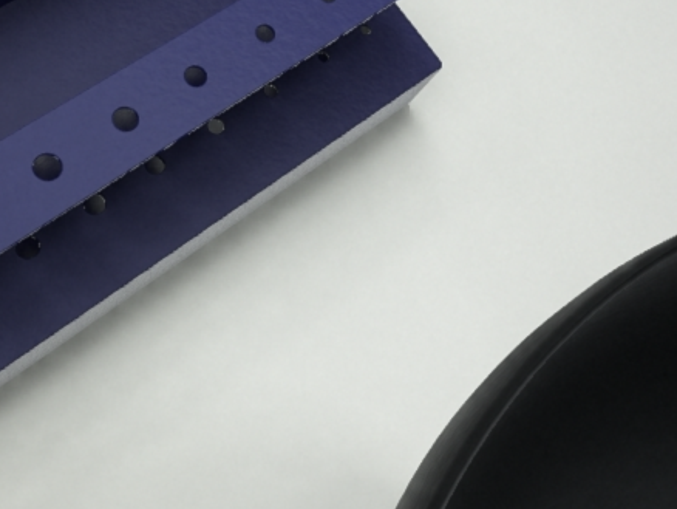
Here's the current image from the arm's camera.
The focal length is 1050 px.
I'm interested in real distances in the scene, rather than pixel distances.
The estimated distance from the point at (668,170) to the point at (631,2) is 6.8 cm.
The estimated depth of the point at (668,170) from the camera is 38.8 cm.
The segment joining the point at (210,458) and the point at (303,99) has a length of 11.1 cm.
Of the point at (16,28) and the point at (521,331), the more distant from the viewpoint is the point at (521,331).
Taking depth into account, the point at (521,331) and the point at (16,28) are 18.7 cm apart.
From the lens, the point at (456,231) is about 35.6 cm away.
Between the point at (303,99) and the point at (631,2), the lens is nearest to the point at (303,99).
